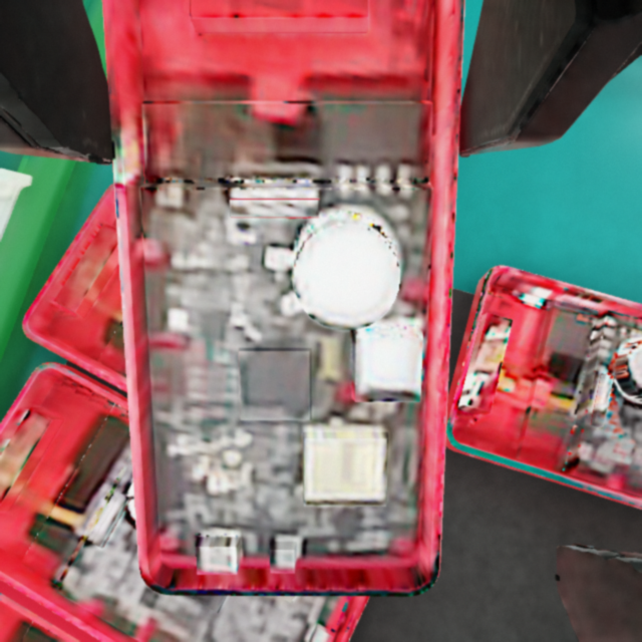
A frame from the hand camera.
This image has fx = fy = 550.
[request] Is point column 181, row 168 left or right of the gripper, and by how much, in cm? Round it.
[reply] With respect to the gripper tips, the lateral displacement of point column 181, row 168 is 2 centimetres left.
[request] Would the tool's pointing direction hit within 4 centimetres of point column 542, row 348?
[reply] no
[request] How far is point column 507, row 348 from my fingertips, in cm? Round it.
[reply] Measured from the fingertips, point column 507, row 348 is 14 centimetres away.
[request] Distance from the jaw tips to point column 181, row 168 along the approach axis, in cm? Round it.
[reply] In the gripper's forward direction, the gap from the tips to point column 181, row 168 measures 4 centimetres.
